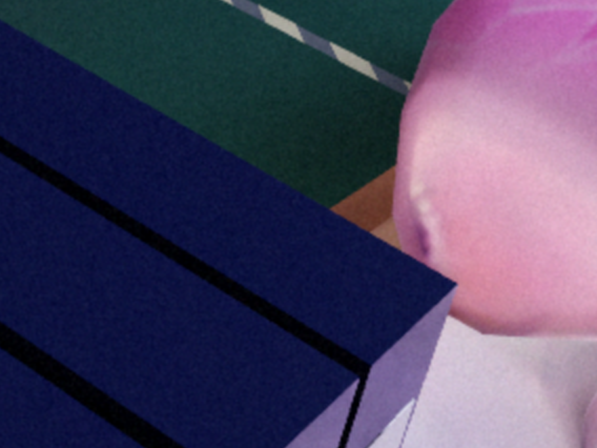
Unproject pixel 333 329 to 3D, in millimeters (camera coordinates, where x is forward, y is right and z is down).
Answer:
(175, 4, 13)

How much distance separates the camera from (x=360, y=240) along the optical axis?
19.3 centimetres

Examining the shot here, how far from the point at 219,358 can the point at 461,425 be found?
502 mm

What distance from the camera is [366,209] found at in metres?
1.041

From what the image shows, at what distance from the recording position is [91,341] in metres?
0.162

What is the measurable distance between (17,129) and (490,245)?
458mm

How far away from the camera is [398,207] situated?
0.666 meters

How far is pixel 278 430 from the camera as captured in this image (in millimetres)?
157

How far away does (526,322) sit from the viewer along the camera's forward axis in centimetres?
63.2

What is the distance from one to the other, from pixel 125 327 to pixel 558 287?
0.490m

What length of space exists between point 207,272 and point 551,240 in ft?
1.572

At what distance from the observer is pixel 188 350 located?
0.165 m

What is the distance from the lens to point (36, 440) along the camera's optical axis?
0.147m

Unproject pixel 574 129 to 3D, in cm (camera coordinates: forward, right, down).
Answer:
(68.4, 13.9, -4.7)

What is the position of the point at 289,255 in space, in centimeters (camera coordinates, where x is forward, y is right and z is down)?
(18.6, -0.1, 0.4)

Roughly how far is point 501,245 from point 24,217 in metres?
0.475

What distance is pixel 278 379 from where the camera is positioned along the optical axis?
16.4cm
